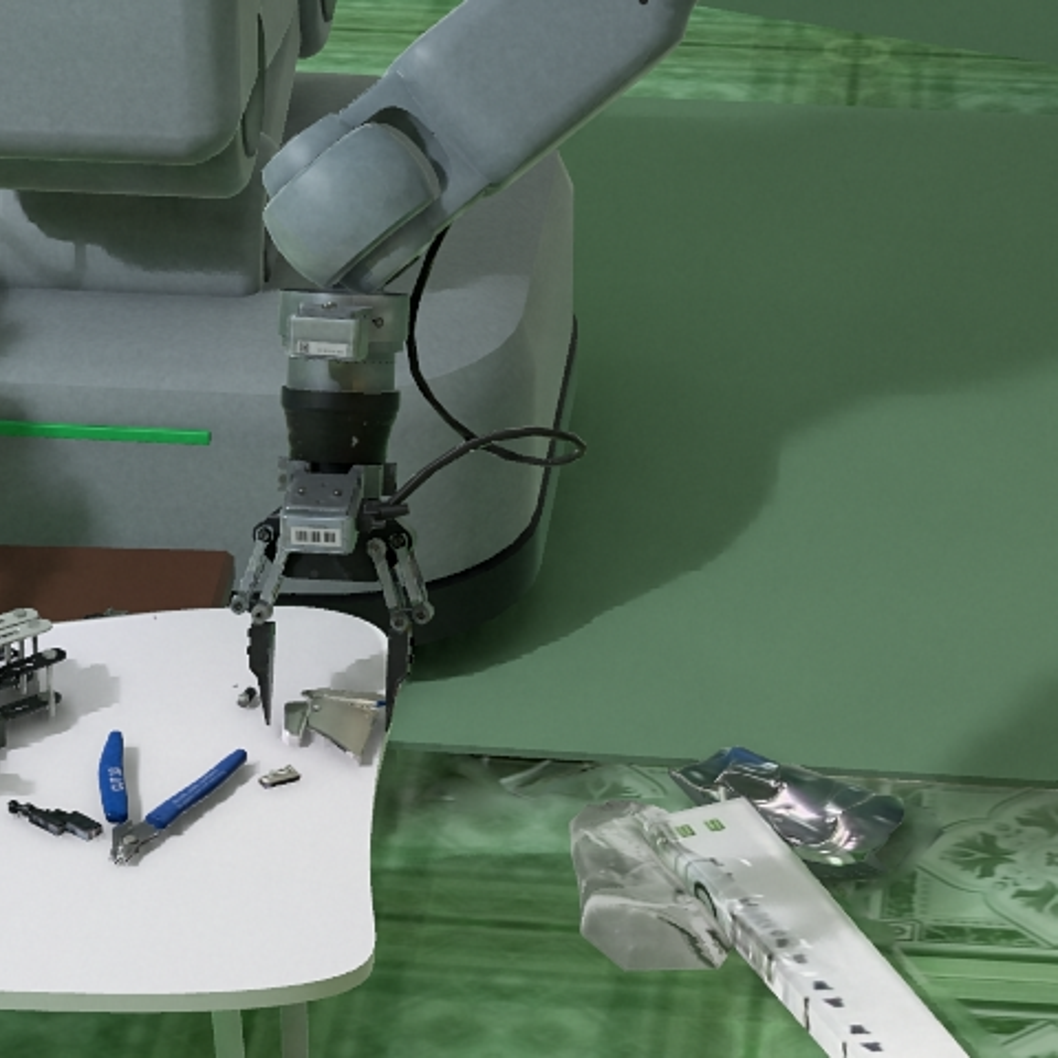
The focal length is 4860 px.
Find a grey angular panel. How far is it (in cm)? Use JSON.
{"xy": [329, 721], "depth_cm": 280.4}
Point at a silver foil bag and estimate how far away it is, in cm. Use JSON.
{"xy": [847, 840], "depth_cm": 319.2}
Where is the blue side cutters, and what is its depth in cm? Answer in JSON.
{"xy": [142, 832], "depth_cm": 271.0}
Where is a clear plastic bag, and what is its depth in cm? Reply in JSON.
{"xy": [620, 913], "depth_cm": 310.1}
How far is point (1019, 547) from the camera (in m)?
3.593
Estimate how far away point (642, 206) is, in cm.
416.7
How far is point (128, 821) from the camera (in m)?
2.727
